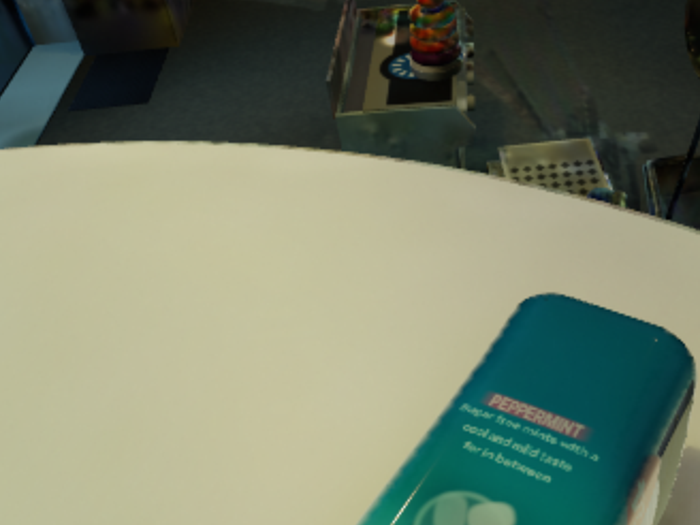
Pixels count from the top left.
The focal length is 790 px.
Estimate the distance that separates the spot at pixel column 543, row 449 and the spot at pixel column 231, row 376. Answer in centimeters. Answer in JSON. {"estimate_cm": 12.4}
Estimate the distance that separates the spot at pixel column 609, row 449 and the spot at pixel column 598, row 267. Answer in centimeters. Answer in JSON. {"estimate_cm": 12.3}
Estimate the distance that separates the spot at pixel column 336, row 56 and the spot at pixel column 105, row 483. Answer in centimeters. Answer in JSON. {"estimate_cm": 158.1}
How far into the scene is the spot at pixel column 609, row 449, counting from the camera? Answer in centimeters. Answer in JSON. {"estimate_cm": 12.7}
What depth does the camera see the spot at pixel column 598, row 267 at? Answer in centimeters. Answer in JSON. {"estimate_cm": 24.0}
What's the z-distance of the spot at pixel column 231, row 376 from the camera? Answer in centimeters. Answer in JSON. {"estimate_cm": 23.3}
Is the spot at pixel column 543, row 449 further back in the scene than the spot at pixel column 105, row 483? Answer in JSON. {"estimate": false}
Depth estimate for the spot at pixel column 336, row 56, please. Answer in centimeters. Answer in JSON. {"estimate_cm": 171.2}
